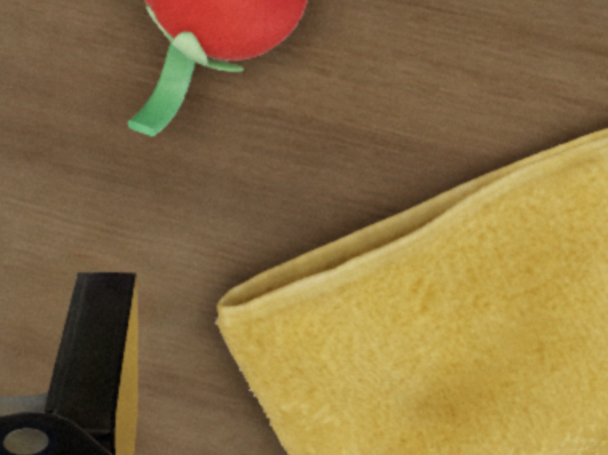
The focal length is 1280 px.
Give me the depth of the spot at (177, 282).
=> 18.2 in from the camera.
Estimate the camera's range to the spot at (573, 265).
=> About 16.8 in.
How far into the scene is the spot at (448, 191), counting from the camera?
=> Around 17.5 in.
